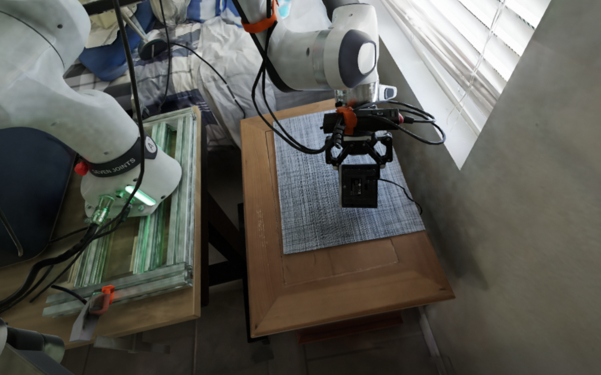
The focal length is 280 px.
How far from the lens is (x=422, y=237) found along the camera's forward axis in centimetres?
64.6

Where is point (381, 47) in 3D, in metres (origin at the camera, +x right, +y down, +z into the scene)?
(0.260, -0.455, 0.905)

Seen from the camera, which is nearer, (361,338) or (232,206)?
(361,338)

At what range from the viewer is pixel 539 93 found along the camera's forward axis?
0.360 meters

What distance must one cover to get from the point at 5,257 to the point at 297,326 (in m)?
0.629

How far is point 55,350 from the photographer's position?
204 mm

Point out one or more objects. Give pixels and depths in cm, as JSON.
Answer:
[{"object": "black alarm clock", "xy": [356, 180], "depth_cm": 62.3}]

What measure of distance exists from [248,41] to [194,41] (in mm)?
243

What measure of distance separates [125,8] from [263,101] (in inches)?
31.57

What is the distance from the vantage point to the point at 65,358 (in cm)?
122.2

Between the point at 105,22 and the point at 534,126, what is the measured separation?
1.635m

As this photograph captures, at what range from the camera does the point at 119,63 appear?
1114mm

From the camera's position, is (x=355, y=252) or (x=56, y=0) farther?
(x=355, y=252)

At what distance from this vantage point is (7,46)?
334 mm

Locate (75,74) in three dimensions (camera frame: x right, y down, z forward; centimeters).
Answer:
(-93.7, -47.3, 116.3)

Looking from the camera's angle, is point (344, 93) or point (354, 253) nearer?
point (344, 93)

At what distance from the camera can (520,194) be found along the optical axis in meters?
0.437

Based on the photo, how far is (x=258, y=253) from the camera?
0.685 meters
